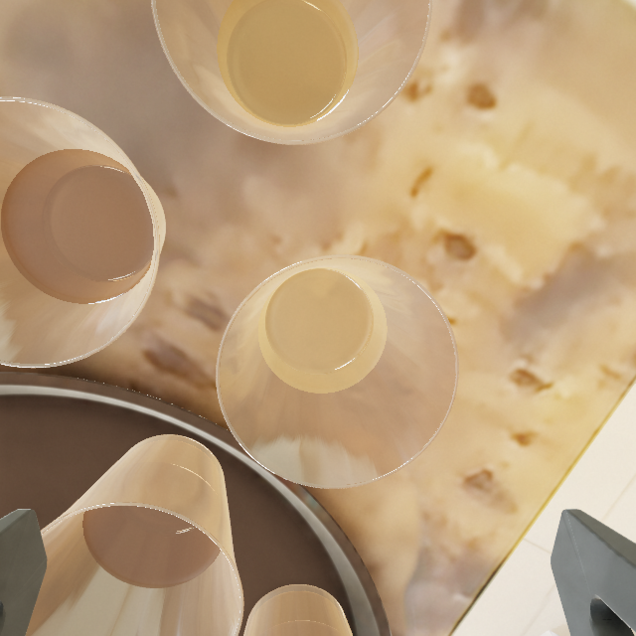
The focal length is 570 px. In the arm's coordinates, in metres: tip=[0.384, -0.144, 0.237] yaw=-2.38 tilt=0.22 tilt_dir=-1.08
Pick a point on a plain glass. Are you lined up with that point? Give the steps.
Plain glass: pixel (370, 376)
Where the gripper would land: (285, 344)
Error right in the image: about 0.036 m
Error up in the image: about -0.013 m
Image right, in the arm's axes = (cos(yaw), sin(yaw)) = (cos(-2.38), sin(-2.38)) = (-0.724, -0.690)
Image up, in the arm's axes = (-sin(yaw), cos(yaw)) = (0.690, -0.724)
Move = error right * image right + error up * image up = 0.036 * (-0.724, -0.690) + (-0.013) * (0.690, -0.724) = (-0.035, -0.015) m
Target = tip + move = (0.384, -0.144) + (-0.035, -0.015) = (0.349, -0.159) m
Length of the move = sqrt((-0.035)^2 + (-0.015)^2) = 0.038 m
Lined up (within 0.02 m)? 0.038 >= 0.02, so no
